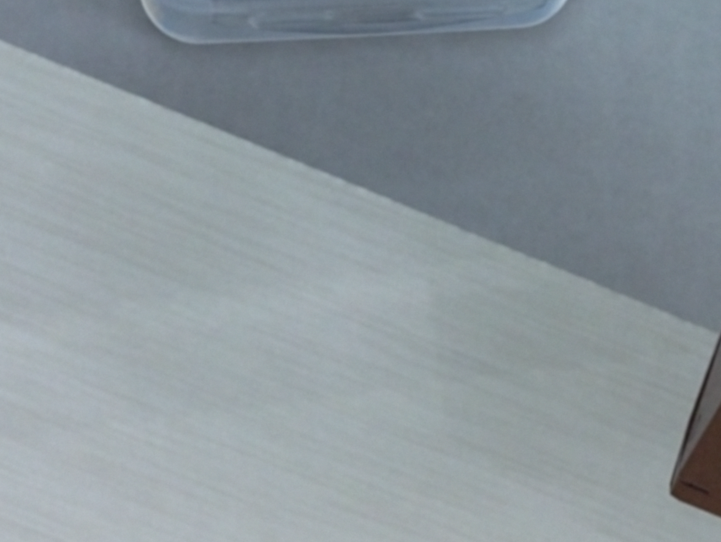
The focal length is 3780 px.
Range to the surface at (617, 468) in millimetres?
765 millimetres or so.

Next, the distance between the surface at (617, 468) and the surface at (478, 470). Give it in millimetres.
Roughly 28 millimetres in a straight line.

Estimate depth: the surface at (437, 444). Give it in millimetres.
Around 764 millimetres.

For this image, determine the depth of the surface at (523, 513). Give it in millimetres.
I'd estimate 762 millimetres.

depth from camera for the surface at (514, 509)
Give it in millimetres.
The depth is 762 millimetres.

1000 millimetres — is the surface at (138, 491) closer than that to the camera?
yes

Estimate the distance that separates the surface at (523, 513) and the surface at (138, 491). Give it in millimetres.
roughly 77 millimetres

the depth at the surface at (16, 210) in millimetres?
Its depth is about 766 millimetres.

